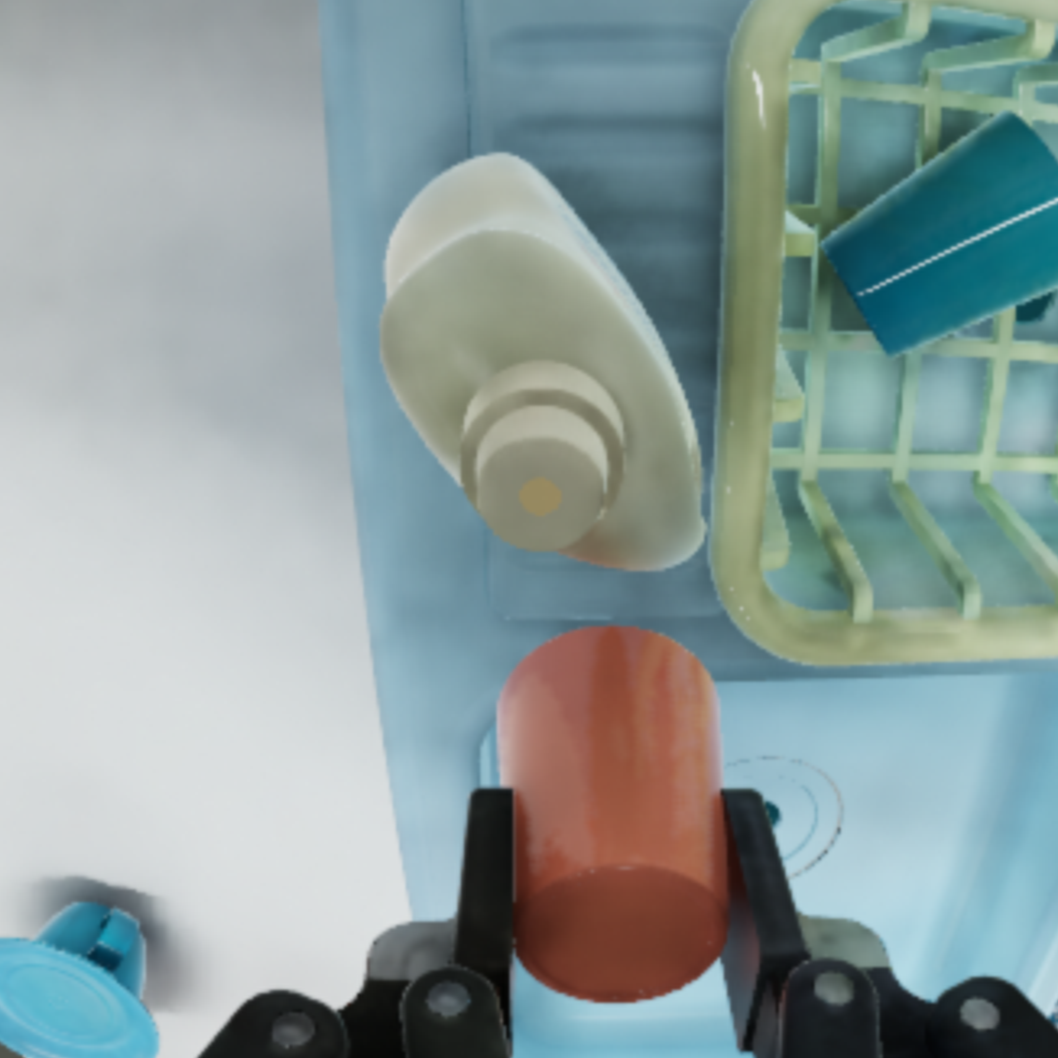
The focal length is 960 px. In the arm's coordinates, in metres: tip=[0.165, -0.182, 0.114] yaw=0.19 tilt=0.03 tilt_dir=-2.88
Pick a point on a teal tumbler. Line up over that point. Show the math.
Teal tumbler: pixel (975, 261)
Spot straight below the gripper: (603, 645)
Gap right in the image ≈ 0.075 m
Gap up in the image ≈ 0.082 m
Image right, in the arm's axes = (cos(yaw), sin(yaw)) = (cos(0.19), sin(0.19)) = (0.982, 0.189)
Image up, in the arm's axes = (-sin(yaw), cos(yaw)) = (-0.189, 0.982)
Move = gap right · image right + gap up · image up = 0.075 · (0.982, 0.189) + 0.082 · (-0.189, 0.982) = (0.058, 0.095) m
New position = tip + move = (0.165, -0.182) + (0.058, 0.095) = (0.223, -0.087) m
Distance to move = √(0.058² + 0.095²) = 0.111 m
Lined up before the move (within 0.02 m)? 0.111 ≥ 0.02, so no
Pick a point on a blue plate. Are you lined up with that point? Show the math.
Blue plate: pixel (17, 997)
Spot straight below the gripper: (603, 645)
Gap right in the image ≈ -0.245 m
Gap up in the image ≈ -0.223 m
Image right, in the arm's axes = (cos(yaw), sin(yaw)) = (cos(0.19), sin(0.19)) = (0.982, 0.189)
Image up, in the arm's axes = (-sin(yaw), cos(yaw)) = (-0.189, 0.982)
Move = gap right · image right + gap up · image up = -0.245 · (0.982, 0.189) + (-0.223) · (-0.189, 0.982) = (-0.198, -0.265) m
New position = tip + move = (0.165, -0.182) + (-0.198, -0.265) = (-0.033, -0.447) m
Distance to move = √((-0.198)² + (-0.265)²) = 0.331 m
Lined up (within 0.02 m)? 0.331 ≥ 0.02, so no
